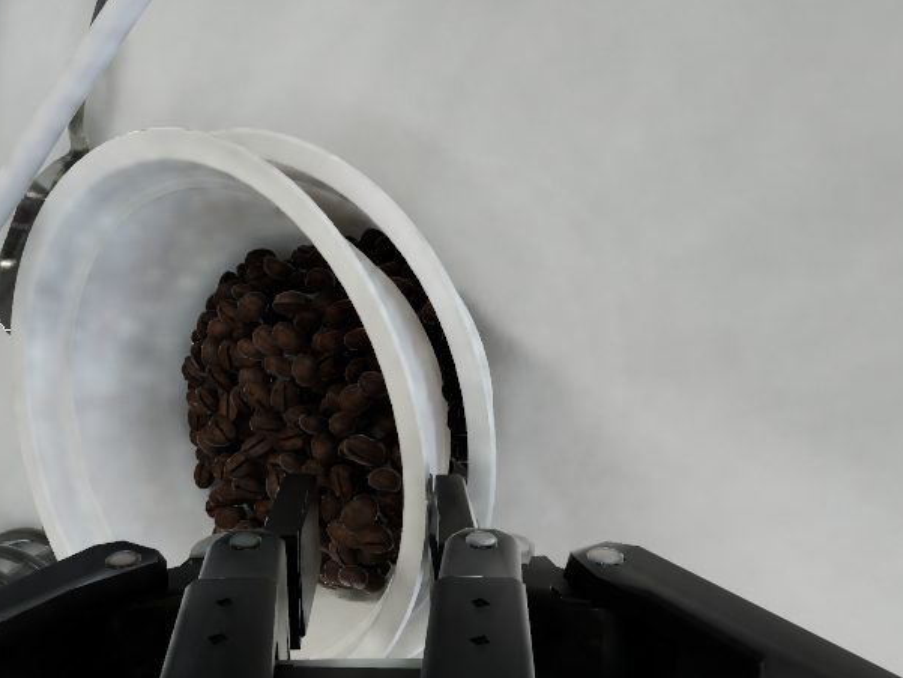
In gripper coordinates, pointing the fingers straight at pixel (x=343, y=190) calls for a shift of 7 millimetres left and 68 millimetres up.
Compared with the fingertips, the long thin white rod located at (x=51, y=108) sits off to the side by 81 millimetres left.
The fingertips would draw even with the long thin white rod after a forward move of 56 millimetres.
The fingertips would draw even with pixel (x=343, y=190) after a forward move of 34 millimetres.
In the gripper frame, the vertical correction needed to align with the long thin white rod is 88 millimetres up.
